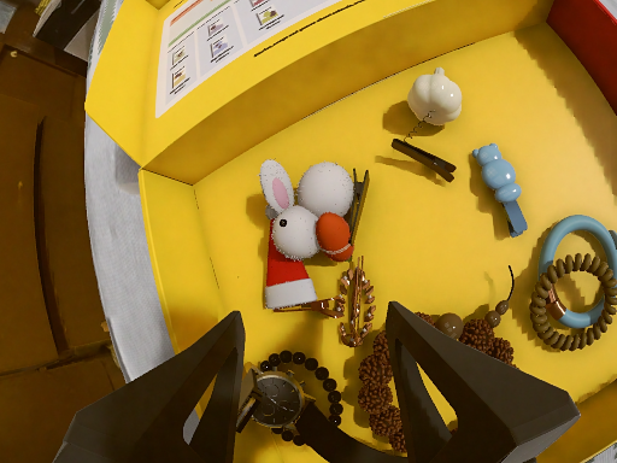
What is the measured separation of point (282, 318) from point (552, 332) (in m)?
0.170

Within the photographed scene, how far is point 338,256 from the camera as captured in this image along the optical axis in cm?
15.6

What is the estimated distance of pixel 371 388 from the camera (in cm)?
14.4

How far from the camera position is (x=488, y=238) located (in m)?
0.145

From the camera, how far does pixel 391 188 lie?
0.170 metres

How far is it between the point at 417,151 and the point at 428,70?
0.225ft

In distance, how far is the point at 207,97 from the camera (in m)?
0.163

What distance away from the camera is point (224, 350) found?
8.6 centimetres

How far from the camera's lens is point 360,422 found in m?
0.159

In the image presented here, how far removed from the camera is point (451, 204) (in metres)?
0.156

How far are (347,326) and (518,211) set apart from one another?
0.400 ft

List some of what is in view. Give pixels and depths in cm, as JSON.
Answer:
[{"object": "blue hair clip", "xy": [495, 174], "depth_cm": 13.6}, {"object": "black bead bracelet", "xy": [283, 357], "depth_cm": 17.3}, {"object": "brown coil hair tie", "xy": [544, 332], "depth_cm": 12.0}, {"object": "white rabbit hair clip", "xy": [304, 227], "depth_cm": 15.2}]

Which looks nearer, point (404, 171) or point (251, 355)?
point (404, 171)

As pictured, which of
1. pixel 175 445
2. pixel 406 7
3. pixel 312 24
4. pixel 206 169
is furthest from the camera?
pixel 206 169

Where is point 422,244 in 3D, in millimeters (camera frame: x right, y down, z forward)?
(66, 7, 160)

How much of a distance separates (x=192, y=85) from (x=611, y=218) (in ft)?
0.974

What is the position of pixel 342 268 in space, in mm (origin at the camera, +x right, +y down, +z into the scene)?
(21, 22, 176)

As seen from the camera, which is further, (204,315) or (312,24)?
(204,315)
